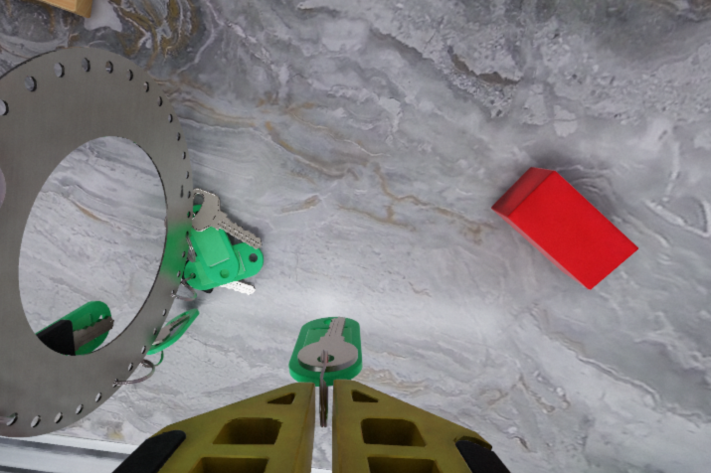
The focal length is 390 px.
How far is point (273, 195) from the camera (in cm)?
23.1
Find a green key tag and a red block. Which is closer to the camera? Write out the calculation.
Green key tag: pixel (319, 352), depth ≈ 11.5 cm
Red block: pixel (555, 213), depth ≈ 19.0 cm
Compare the depths: 11.5 < 19.0
Closer: green key tag
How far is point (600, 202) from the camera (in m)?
0.21
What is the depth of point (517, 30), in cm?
19.4
